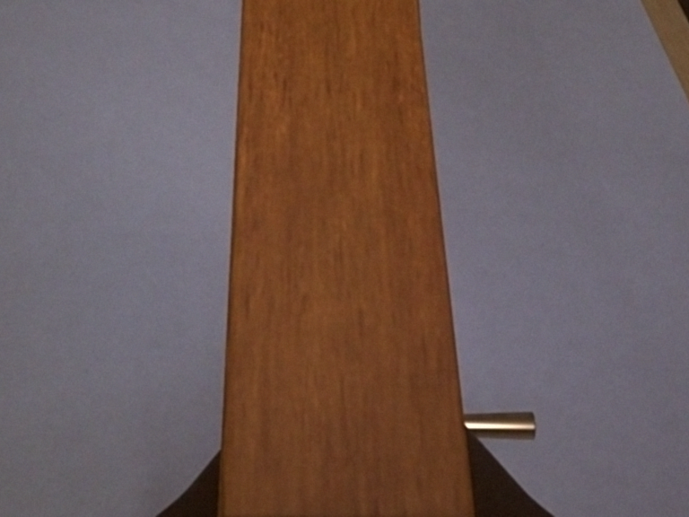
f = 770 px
Operator: Give me the range from the camera to the metal peg @ column 514, row 423.
(1) 12.3 cm (2) 21.3 cm
Robot: 2
Operator: What's the extra depth of the spot at pixel column 231, row 78 beyond the spot at pixel column 64, row 408?
(1) 32.4 cm (2) 17.3 cm (3) 9.2 cm
Robot: 3
Operator: How long would a straight line from the spot at pixel column 47, row 339 to the metal peg @ column 514, row 423 be?
(1) 10.7 cm (2) 15.0 cm (3) 5.4 cm (4) 7.6 cm
Robot: 2
Operator: How far back from the lens is the spot at pixel column 165, row 29?
(1) 10.4 cm (2) 18.7 cm (3) 33.5 cm (4) 5.8 cm
Robot: 3
Operator: Let me know the depth of the spot at pixel column 332, row 502.
(1) 12.6 cm (2) 8.7 cm (3) 6.0 cm
Robot: 3
Operator: How far away from the viewer does the spot at pixel column 47, row 339 sit?
(1) 25.0 cm (2) 11.8 cm (3) 5.5 cm
Robot: 1
Operator: What's the depth to the spot at pixel column 283, row 498?
(1) 0.8 cm (2) 3.0 cm (3) 1.5 cm (4) 6.0 cm
Robot: 4
Operator: does the camera sit more than 20 cm from the spot at pixel column 686, row 147
(1) No (2) Yes
Robot: 2
